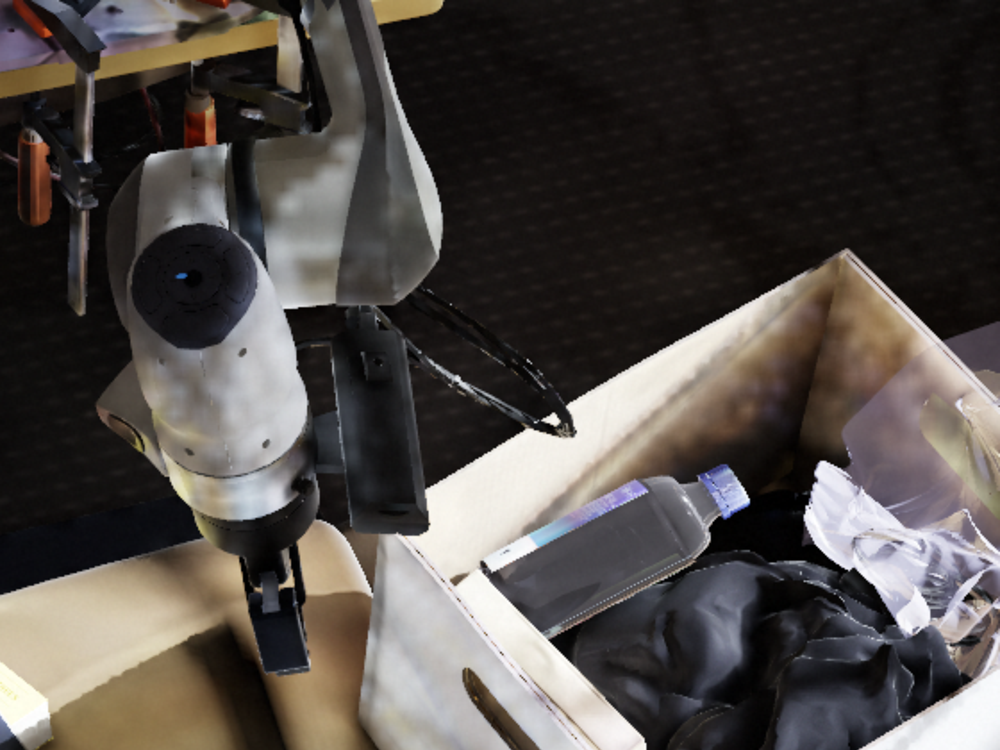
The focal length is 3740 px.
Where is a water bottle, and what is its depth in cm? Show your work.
Position in the image: (584, 561)
Opposite edges: (582, 507), (628, 596)
Apparent size = √((628 − 582)² + (596 − 507)²) = 100 px
Real size ≈ 6.8 cm
Distance = focal length × real size / apparent size = 3740 × 6.8 / 100 = 254.3 cm
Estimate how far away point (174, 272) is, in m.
2.00
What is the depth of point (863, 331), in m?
2.54
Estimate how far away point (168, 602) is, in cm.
265.4
